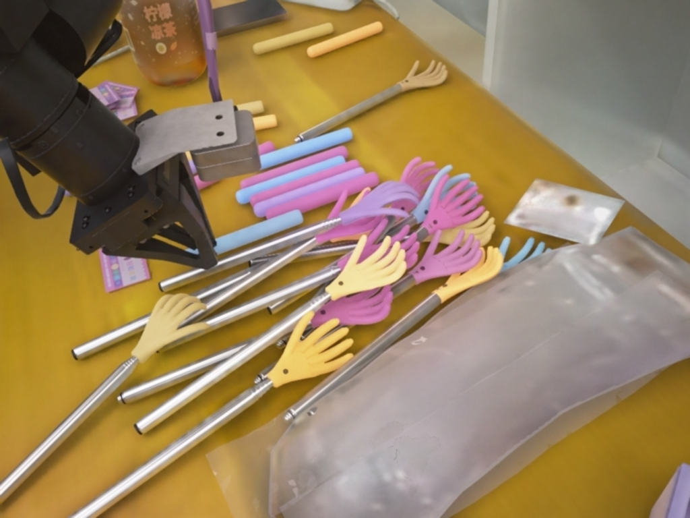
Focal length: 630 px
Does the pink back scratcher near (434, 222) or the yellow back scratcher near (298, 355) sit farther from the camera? The pink back scratcher is the more distant one.
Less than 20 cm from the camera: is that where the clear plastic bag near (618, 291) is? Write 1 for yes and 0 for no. 0
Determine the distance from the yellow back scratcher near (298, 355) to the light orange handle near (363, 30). Just about 50.8 cm.
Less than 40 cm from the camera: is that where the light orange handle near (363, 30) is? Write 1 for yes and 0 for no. 0
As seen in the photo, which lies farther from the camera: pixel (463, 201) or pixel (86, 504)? It would be pixel (463, 201).
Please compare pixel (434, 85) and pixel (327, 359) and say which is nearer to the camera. Pixel (327, 359) is the nearer one.
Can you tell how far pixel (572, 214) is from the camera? Looks like 46.2 cm.
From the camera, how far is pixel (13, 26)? It's 31.2 cm away.
